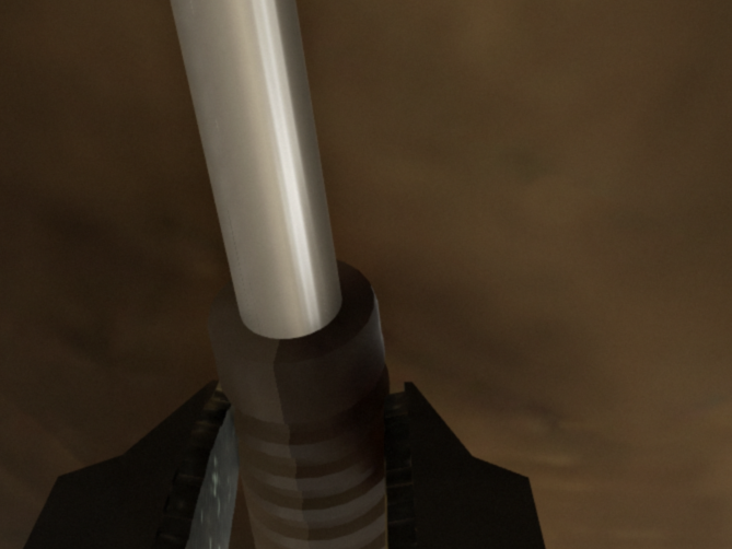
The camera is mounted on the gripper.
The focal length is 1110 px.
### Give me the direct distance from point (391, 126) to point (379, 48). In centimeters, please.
From point (391, 126) to point (379, 48) it is 1.0 cm.

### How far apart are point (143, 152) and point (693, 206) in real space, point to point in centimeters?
Measured in 3D, the distance from point (143, 152) to point (693, 206) is 6.8 cm.

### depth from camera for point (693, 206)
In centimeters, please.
In this image, the depth of point (693, 206) is roughly 13.3 cm.

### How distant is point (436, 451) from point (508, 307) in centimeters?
The vector from point (508, 307) to point (436, 451) has a length of 3.9 cm.

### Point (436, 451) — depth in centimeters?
Point (436, 451) is at a depth of 11.3 cm.

